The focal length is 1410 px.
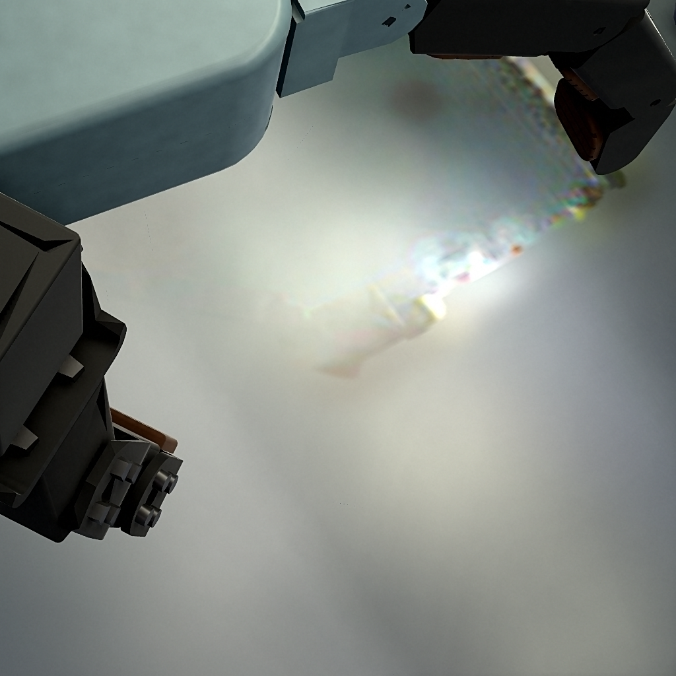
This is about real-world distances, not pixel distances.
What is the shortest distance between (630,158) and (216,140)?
137 millimetres

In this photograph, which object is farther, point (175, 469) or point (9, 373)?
point (175, 469)

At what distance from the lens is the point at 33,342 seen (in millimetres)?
180

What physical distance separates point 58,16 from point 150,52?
0.014m

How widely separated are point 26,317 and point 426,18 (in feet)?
0.285

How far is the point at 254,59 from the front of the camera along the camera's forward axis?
0.655 ft

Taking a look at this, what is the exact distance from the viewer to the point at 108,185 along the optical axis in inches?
8.27

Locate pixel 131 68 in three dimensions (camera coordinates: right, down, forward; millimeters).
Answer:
(-29, -37, 195)

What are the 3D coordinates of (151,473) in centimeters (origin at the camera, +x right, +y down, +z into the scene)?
(-3.4, 2.5, 25.4)

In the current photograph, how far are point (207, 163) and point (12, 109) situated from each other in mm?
38

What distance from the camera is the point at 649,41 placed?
26.5cm

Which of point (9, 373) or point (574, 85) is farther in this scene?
point (574, 85)

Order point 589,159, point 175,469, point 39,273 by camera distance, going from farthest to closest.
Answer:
point 589,159, point 175,469, point 39,273

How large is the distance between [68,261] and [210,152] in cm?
4.6

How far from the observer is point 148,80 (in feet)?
0.639

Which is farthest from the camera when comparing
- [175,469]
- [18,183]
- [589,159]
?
[589,159]

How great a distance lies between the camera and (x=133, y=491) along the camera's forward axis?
253 millimetres

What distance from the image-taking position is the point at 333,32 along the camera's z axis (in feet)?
0.703

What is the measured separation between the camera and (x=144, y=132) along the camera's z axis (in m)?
0.201

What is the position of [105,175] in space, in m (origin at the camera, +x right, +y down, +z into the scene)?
(-0.034, -0.024, 0.207)

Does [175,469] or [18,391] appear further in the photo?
[175,469]

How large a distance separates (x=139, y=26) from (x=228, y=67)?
14 mm

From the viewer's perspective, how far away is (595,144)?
1.005 feet
